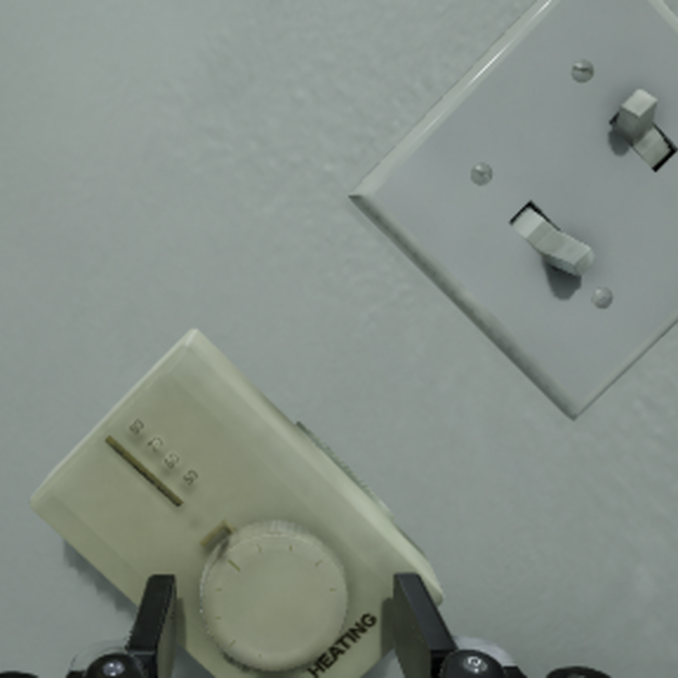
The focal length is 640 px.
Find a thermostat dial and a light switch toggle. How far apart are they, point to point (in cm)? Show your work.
Thermostat dial: at (271, 615), depth ≈ 18.7 cm
Light switch toggle: at (573, 260), depth ≈ 20.6 cm
Gap across the image ≈ 14.4 cm
Depth gap = 20.6 - 18.7 = 1.9 cm
Distance = √(gap across the image² + depth gap²) = √(14.4² + 1.9²) = 14.5 cm
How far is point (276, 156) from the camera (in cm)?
21.9
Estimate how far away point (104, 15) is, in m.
0.213
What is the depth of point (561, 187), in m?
0.215
